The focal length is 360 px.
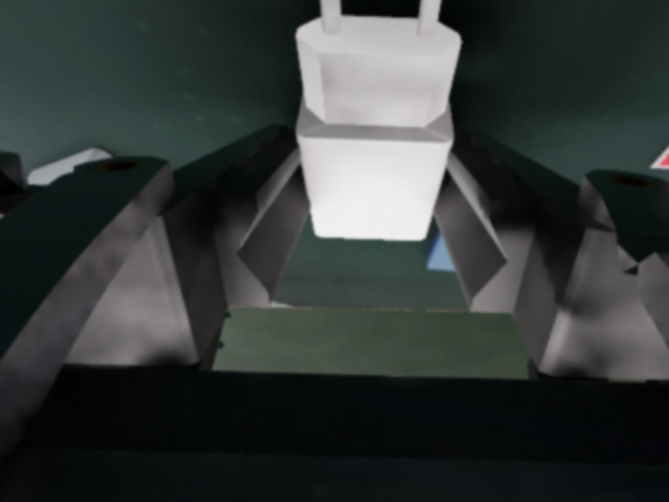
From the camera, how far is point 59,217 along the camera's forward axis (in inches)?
1.29

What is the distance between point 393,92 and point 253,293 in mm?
51

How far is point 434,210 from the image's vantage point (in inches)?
3.85

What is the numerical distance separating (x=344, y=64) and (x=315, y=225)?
52 mm

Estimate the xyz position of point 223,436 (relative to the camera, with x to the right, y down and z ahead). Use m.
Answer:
(-0.006, 0.010, 0.020)

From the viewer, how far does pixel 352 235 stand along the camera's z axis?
0.378 ft

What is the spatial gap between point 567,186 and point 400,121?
0.041m

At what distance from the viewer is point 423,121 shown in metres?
0.080

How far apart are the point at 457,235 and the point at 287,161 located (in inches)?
1.57

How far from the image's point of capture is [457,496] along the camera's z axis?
0.052 ft

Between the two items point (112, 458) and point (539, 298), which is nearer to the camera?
point (112, 458)

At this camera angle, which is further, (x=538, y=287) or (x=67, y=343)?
(x=538, y=287)

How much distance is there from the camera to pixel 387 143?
0.081 m

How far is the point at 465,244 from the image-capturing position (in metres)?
0.071

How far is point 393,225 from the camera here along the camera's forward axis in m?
0.108

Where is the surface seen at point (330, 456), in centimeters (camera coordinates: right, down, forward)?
(0.0, 1.0, 1.8)

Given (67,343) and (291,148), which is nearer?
(67,343)

